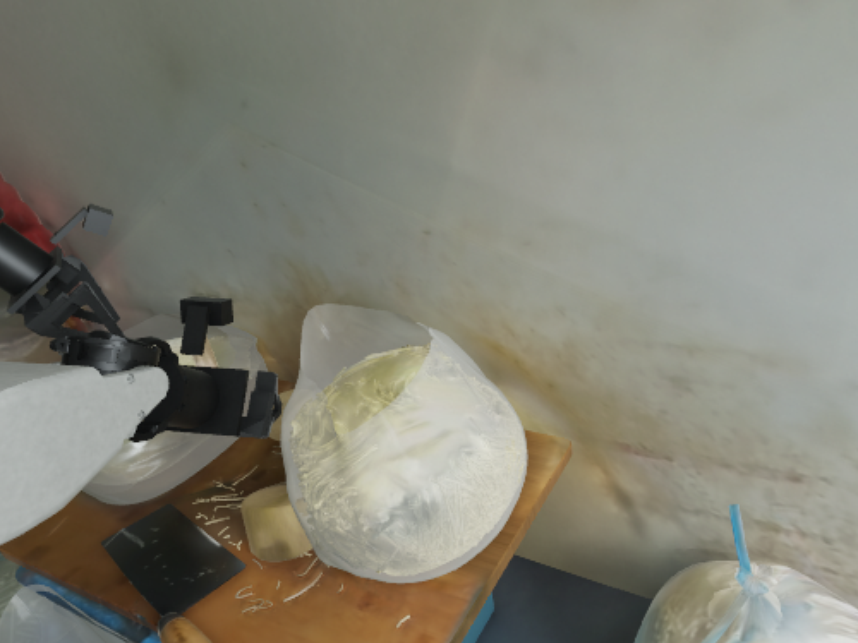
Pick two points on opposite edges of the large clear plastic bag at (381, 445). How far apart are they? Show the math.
Real span ≈ 23.0 cm
Edge pixels: (281, 423), (524, 478)
Span in the image = √((524 - 281)² + (478 - 423)²) = 249 px
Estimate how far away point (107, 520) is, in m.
0.69
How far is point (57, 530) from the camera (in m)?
0.69
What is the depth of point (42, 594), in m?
0.63
